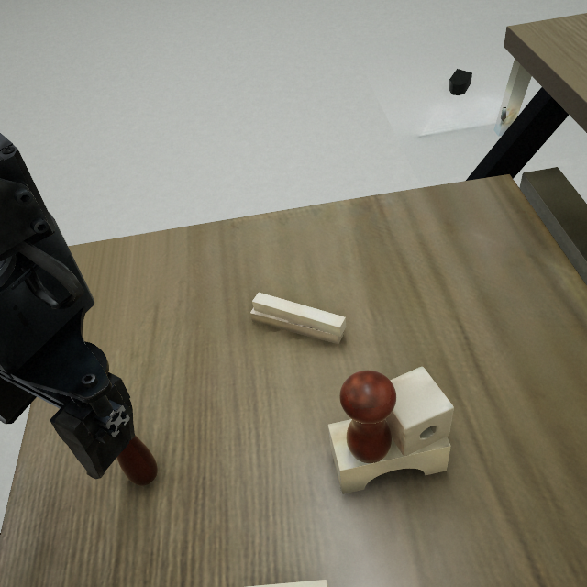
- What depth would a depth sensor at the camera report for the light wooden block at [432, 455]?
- about 0.314 meters
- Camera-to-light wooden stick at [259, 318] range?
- about 0.420 meters
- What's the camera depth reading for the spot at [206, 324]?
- about 0.431 meters
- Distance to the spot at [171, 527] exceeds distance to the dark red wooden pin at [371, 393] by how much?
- about 0.056 meters
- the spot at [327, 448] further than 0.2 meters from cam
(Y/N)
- Y
